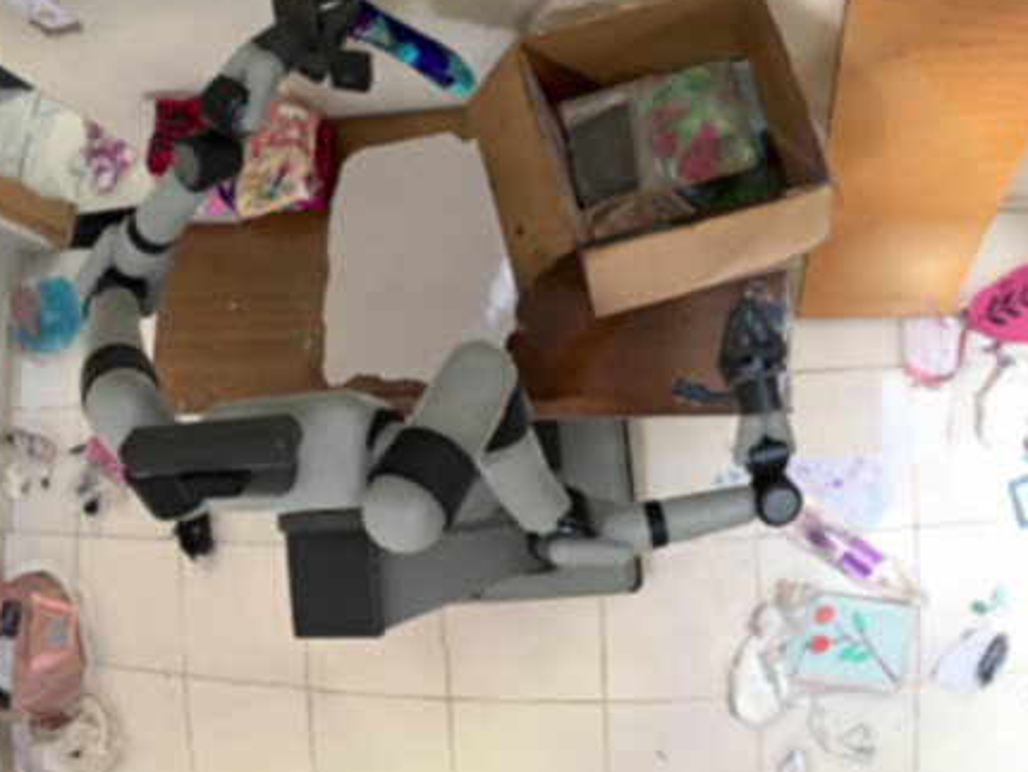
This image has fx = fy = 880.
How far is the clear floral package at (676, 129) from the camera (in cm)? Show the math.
Physical span ≈ 16.6 cm
Edges: (633, 140), (743, 113)
Span in the image = √((743 - 633)² + (140 - 113)²) = 113 px
Depth = focal length · physical span / span in the image = 880 · 16.6 / 113 = 129.3 cm
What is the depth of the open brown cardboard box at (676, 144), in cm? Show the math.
Physical span ≈ 44.3 cm
Edges: (492, 194), (810, 108)
Span in the image = √((810 - 492)² + (194 - 108)²) = 329 px
Depth = focal length · physical span / span in the image = 880 · 44.3 / 329 = 118.5 cm
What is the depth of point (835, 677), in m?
1.928
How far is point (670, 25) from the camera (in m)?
1.190
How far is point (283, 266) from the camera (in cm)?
157.9
